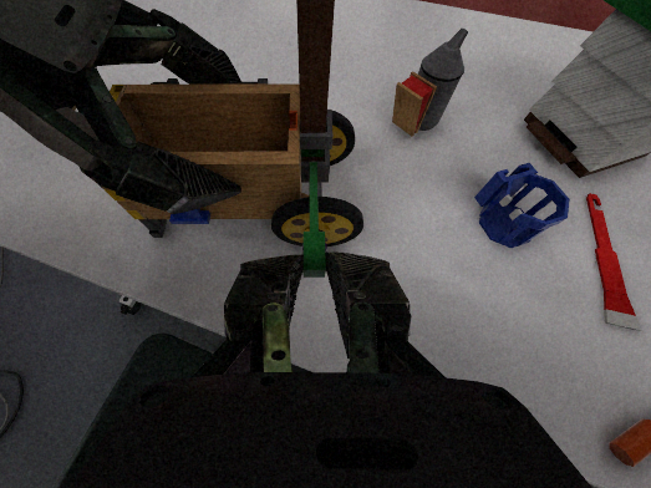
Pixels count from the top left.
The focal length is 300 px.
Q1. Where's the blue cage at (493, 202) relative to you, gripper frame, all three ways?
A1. 17.4 cm to the right, 1.3 cm up and 10.1 cm forward

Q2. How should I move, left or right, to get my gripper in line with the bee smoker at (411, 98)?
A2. right

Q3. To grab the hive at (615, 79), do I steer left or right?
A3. right

